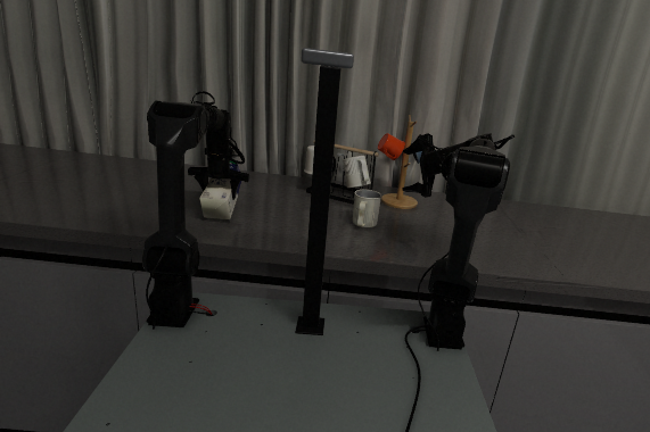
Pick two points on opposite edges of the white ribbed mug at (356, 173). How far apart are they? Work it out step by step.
Actual size ≈ 9.7 cm
Endpoints: (353, 156), (359, 186)
Size in pixels = √((359 - 353)² + (186 - 156)²) = 31 px
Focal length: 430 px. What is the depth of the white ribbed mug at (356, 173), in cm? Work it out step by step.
Depth = focal length · actual size / size in pixels = 430 · 9.7 / 31 = 134.5 cm
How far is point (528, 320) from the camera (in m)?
1.18
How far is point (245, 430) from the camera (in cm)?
68.2
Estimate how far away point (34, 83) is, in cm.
160.3
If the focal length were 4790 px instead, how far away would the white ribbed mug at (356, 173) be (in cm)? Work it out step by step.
Depth = focal length · actual size / size in pixels = 4790 · 9.7 / 31 = 1498.8 cm
